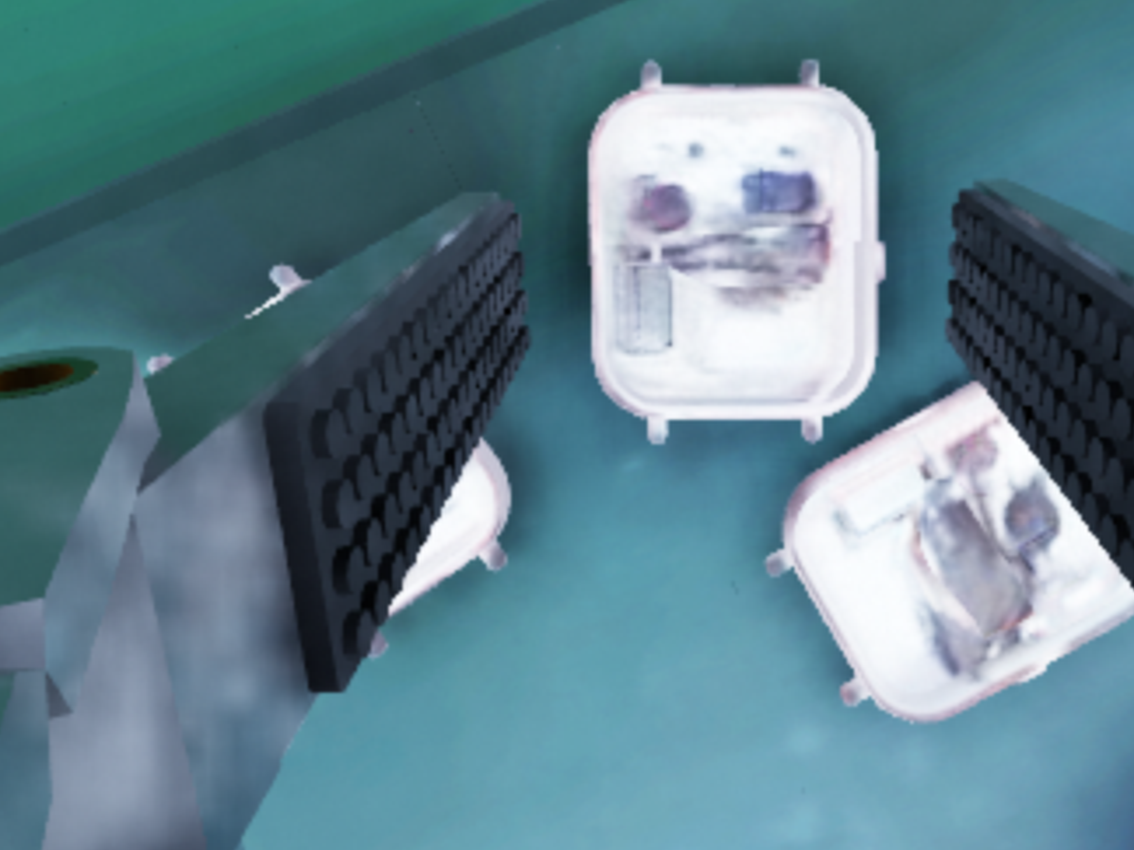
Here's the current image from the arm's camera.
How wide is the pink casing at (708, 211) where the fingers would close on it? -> 41 millimetres
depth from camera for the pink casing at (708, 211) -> 146 millimetres
